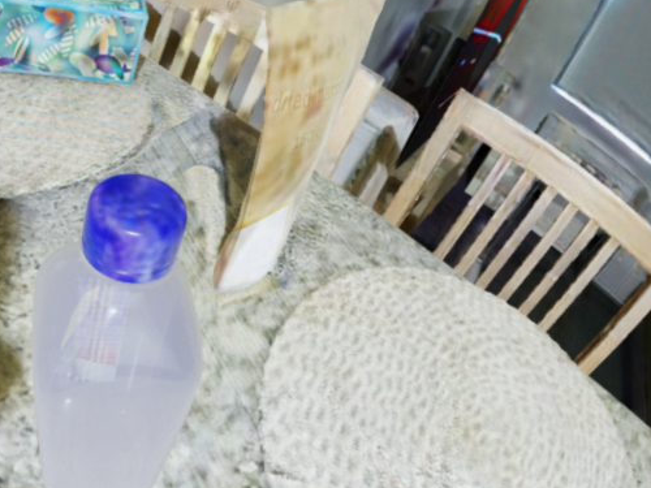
- How much distance separates the camera from the brown bag at pixel (x=300, y=91) in centimeters? Just the number.
= 30.8
- How much distance separates the camera from the tissue box at pixel (x=76, y=27) in centimeters? Just the number.
= 46.2
- How much distance separates the camera from the wooden chair at pixel (x=593, y=206) in centimeters? Just the number.
= 74.5
- How much distance separates the camera from the point at (x=202, y=39) in centimeters? Just the number.
= 114.8
- How much distance separates the camera from the translucent bottle at pixel (x=139, y=341) in centimeters? Just the number.
= 14.8
- How much distance separates the camera from the point at (x=275, y=48) in centimeters? Just the number.
= 26.8
- Say the depth of the point at (x=18, y=342). (in centimeters) Just the number.
= 26.8
- Camera distance of the point at (x=90, y=232) in centimeters? Just the number.
= 13.2
